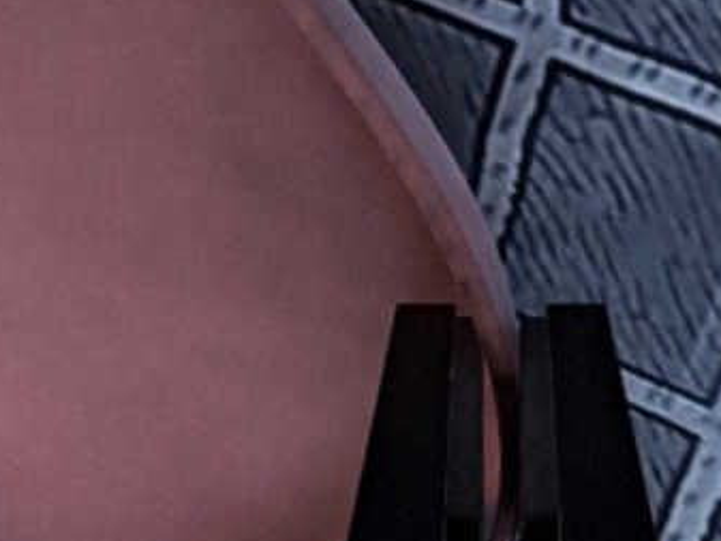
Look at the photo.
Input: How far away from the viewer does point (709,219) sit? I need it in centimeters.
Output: Approximately 18.3 cm.
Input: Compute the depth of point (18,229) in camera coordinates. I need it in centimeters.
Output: The camera is 22.3 cm from point (18,229).
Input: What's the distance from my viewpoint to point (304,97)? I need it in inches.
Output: I'd estimate 7.3 in.
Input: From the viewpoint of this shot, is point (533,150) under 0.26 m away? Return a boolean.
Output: True
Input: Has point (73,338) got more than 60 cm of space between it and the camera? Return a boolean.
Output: False
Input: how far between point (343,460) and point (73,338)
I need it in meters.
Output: Around 0.047 m, point to point.
